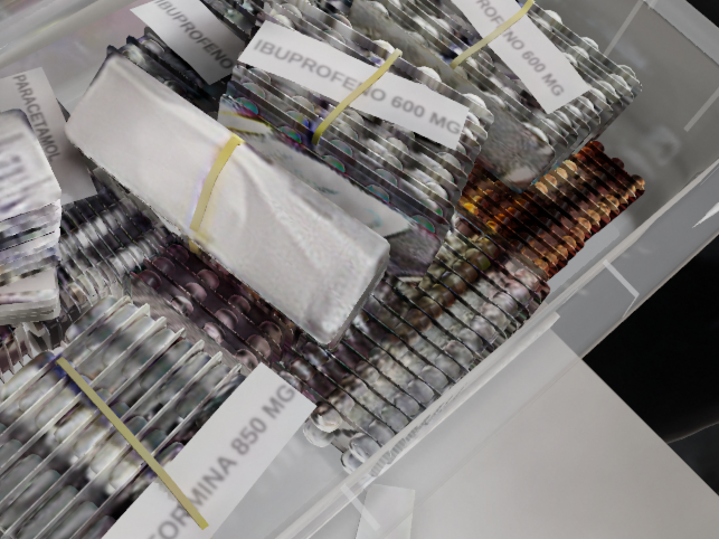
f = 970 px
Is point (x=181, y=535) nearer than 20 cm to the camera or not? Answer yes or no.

No.

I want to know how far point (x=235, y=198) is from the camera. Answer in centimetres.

35.0 cm.

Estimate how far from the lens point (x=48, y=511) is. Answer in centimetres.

27.7 cm.

